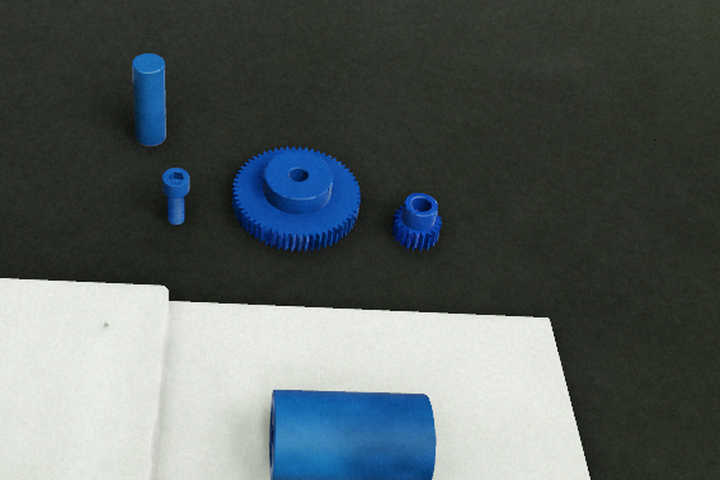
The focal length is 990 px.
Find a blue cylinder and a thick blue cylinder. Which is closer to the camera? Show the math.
Blue cylinder: pixel (145, 131), depth ≈ 50.5 cm
Thick blue cylinder: pixel (339, 448), depth ≈ 34.9 cm
Compare the depths: 34.9 < 50.5
Closer: thick blue cylinder
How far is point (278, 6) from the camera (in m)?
0.61
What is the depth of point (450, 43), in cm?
59.3
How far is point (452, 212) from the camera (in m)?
0.49
